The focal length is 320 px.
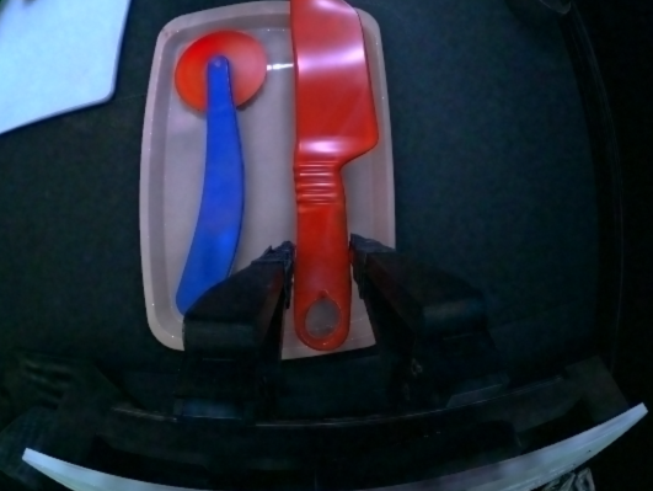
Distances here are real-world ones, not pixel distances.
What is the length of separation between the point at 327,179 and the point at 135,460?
0.425 feet

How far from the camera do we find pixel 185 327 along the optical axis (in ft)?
0.236

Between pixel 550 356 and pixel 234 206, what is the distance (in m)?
0.266

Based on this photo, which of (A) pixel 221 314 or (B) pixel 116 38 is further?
(B) pixel 116 38

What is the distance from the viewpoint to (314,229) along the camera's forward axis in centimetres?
14.0

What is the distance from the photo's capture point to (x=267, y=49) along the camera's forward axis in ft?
0.581

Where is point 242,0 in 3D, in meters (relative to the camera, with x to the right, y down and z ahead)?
(-0.059, -0.171, 0.176)

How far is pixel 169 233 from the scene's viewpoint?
17.9 cm

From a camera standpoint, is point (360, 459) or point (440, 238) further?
point (440, 238)

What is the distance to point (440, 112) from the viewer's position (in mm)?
192

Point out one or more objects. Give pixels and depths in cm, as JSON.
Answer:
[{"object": "toy pizza cutter", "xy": [231, 75], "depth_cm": 16.9}, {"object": "toy knife", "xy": [319, 38], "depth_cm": 13.7}]

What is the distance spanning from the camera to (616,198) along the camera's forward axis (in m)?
0.196

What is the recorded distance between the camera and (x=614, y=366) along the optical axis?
0.682 ft

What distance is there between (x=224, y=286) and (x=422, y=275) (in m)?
0.060

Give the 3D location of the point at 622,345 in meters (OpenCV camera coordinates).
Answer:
(0.274, 0.097, 0.200)

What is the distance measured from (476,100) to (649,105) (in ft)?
0.529

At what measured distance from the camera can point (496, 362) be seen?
6.8 centimetres
